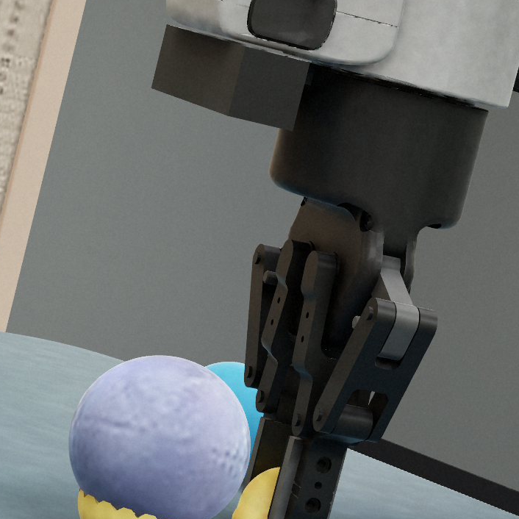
Q1. Does the purple ball at pixel x=146, y=434 surpass 3.8 cm in width? Return a boolean.
A1. True

Q2. Say the depth of the purple ball at pixel x=146, y=434. (Unit: centimetres)
A2. Its depth is about 89.7 cm.

Q3. How much distance separates the camera from the duck at pixel x=251, y=518? (Unit: centimetres)
A3. Close to 100.0 cm.

